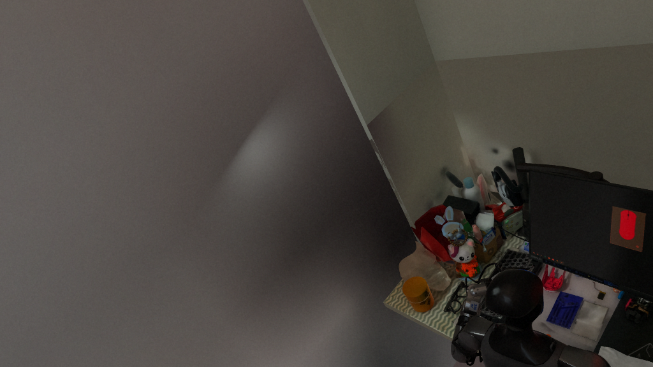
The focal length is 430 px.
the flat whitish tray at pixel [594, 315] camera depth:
4.5 ft
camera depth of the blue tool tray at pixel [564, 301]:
4.8 ft
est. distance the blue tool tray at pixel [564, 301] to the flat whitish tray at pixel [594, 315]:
0.3 ft
